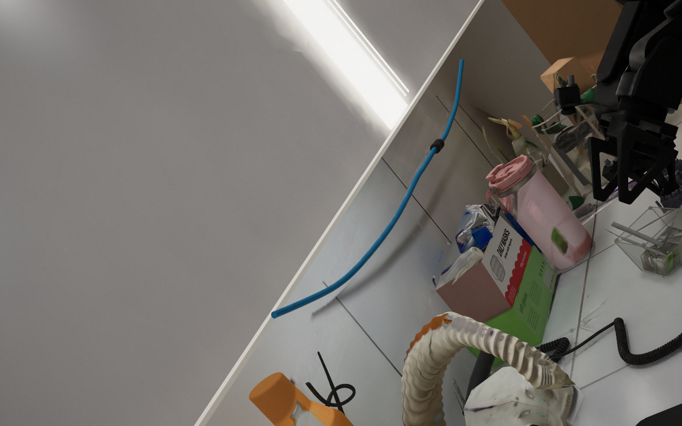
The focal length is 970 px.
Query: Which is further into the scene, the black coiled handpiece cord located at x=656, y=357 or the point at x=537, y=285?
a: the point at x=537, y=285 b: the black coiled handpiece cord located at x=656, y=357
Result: a
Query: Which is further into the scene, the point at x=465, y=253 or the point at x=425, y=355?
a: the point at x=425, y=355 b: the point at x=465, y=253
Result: b
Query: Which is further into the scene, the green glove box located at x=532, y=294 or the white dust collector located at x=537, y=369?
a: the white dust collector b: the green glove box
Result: b
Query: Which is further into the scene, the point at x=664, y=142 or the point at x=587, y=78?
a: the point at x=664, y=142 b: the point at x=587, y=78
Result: b
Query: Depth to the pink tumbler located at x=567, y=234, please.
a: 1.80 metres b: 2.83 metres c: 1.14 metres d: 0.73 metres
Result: a
